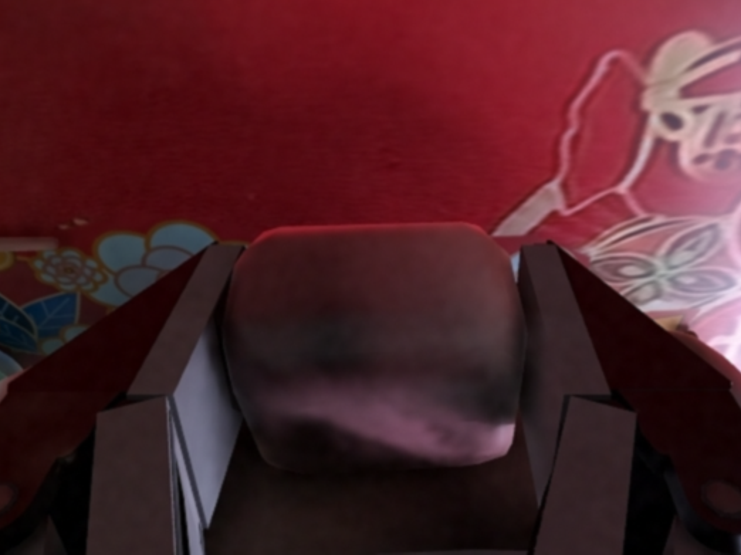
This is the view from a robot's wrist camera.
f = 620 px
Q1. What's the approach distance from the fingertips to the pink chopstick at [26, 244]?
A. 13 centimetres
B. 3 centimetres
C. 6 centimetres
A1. C

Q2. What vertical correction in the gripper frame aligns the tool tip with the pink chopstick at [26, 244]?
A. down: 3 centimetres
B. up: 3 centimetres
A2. A

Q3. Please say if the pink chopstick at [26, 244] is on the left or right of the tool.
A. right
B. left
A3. B

